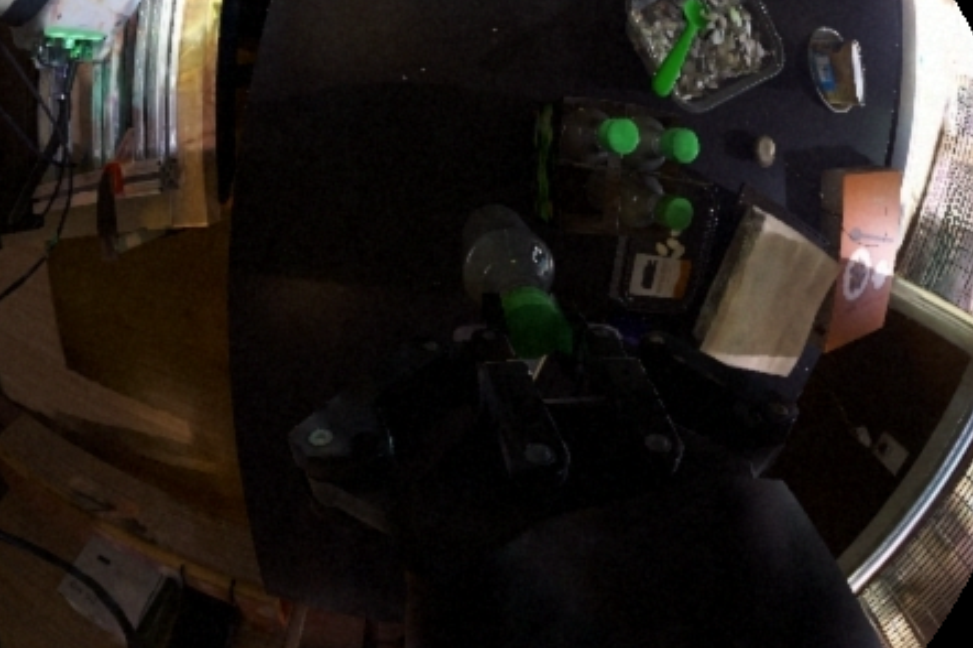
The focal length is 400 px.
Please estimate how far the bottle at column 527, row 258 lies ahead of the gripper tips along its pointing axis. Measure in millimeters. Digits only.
32

